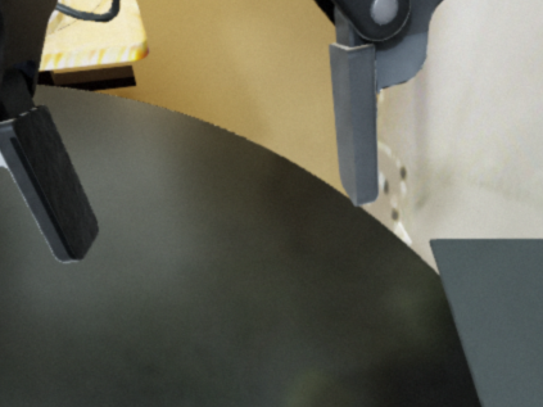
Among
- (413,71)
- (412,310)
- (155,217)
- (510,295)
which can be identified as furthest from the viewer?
(155,217)

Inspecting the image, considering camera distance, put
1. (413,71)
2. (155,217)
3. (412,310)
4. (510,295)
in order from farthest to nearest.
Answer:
(155,217) > (412,310) > (510,295) > (413,71)

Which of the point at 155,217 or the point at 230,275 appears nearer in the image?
the point at 230,275

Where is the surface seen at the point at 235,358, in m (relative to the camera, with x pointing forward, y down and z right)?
(0.275, 0.110, -0.025)

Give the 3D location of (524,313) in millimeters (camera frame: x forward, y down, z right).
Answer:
(155, 43, 96)

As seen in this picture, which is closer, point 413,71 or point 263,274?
point 413,71

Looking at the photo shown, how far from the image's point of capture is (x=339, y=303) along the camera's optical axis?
0.311m

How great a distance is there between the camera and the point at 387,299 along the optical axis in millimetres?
316

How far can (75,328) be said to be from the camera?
28.5cm

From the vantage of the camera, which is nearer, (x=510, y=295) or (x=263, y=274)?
(x=510, y=295)

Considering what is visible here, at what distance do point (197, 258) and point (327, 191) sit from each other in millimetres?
140

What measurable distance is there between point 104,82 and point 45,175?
1.744m

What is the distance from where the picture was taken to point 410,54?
102mm

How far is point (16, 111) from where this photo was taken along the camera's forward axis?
0.103 metres

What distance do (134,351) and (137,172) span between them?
0.604 ft

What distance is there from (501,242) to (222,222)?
23.4 cm

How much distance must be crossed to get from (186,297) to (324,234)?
12.9 cm

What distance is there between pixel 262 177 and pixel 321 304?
0.146 meters

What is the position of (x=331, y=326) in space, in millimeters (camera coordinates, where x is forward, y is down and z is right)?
(297, 93, 45)

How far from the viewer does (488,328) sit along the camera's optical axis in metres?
0.151

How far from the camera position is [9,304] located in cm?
29.5

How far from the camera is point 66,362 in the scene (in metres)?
0.267

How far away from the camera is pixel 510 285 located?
0.532ft
